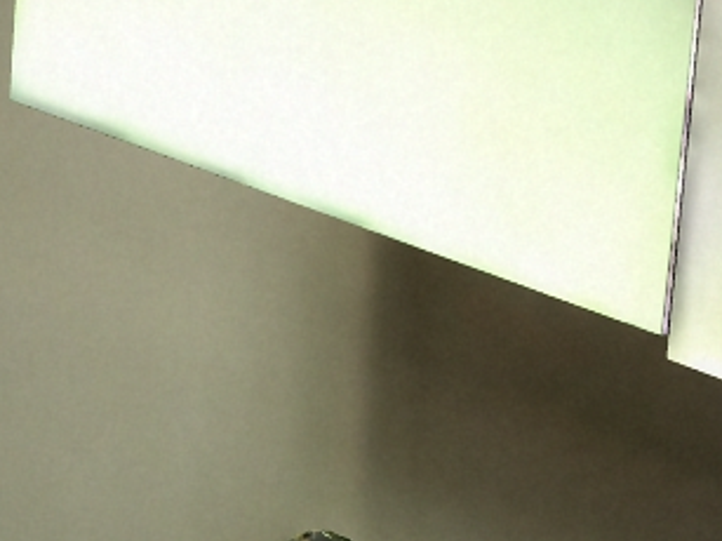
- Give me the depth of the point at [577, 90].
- about 2.93 metres
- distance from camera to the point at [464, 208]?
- about 2.99 metres
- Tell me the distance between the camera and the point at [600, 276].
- about 2.95 metres
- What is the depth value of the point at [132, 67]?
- about 3.08 metres
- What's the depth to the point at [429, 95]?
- about 2.98 metres
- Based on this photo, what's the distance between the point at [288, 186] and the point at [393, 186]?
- about 0.06 metres
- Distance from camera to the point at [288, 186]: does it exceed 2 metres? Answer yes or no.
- yes
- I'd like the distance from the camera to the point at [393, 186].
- about 3.01 metres
